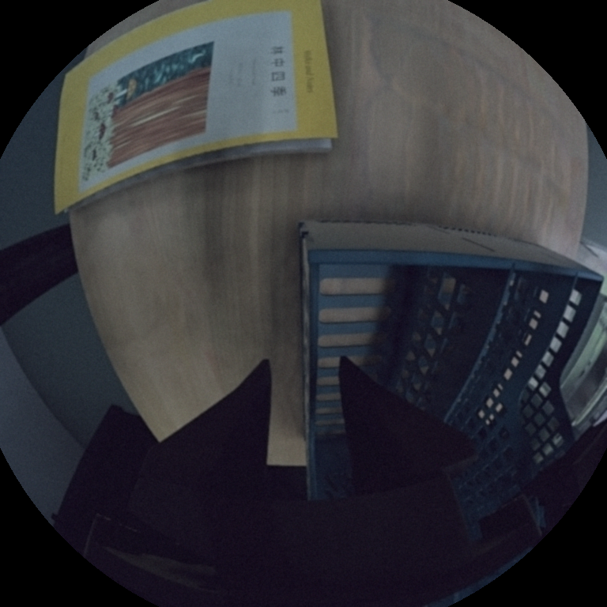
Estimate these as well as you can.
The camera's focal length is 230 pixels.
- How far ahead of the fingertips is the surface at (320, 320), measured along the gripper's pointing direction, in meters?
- 0.067 meters
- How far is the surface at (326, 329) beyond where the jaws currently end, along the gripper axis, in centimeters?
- 6.4 centimeters
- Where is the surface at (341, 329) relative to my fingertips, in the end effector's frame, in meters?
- 0.031 meters right, 0.021 meters down, 0.064 meters forward
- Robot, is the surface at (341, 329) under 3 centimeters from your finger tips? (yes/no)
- no
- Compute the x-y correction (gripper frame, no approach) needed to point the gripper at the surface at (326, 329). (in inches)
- 0.8 inches right, 0.8 inches down
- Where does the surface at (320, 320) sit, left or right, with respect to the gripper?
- right
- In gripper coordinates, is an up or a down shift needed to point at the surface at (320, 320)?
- down
